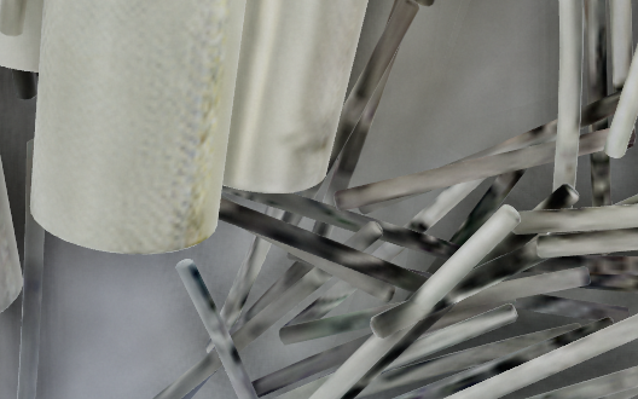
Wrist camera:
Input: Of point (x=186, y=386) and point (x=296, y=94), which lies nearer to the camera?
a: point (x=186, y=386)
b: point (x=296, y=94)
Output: b
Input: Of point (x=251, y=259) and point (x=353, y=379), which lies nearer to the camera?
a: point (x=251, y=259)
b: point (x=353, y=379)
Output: b
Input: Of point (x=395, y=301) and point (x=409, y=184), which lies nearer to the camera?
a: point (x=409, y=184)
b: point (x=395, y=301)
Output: a
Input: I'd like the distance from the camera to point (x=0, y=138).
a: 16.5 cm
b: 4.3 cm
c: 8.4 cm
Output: a
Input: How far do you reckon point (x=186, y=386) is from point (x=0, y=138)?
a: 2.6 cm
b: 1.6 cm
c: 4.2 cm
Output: c
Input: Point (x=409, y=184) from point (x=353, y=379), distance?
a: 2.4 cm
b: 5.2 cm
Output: a
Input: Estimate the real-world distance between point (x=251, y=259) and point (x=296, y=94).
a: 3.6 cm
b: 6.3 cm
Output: a
